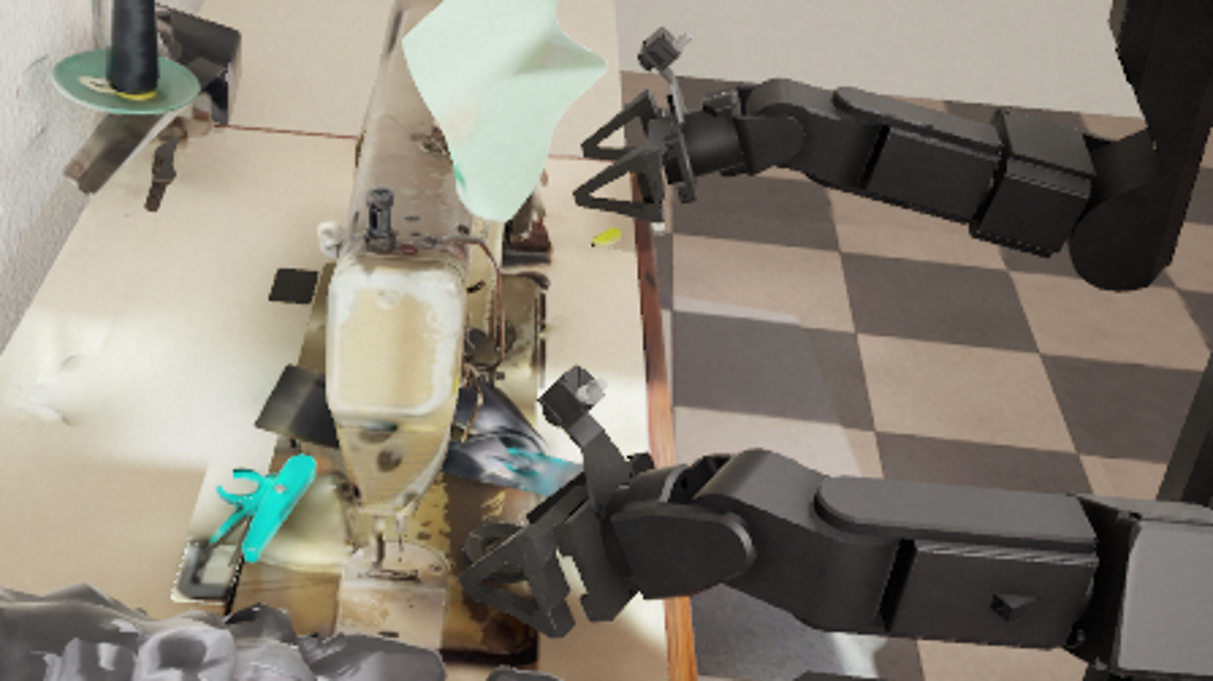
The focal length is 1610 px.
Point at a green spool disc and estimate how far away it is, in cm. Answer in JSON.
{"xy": [80, 85], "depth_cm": 134.0}
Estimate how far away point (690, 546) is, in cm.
88.5
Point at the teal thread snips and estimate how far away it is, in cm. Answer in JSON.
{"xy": [267, 519], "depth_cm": 101.9}
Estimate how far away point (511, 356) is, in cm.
123.5
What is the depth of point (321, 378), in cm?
117.8
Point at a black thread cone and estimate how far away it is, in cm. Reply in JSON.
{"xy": [126, 66], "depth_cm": 133.8}
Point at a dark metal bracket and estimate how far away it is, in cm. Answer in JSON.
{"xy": [104, 150], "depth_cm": 131.5}
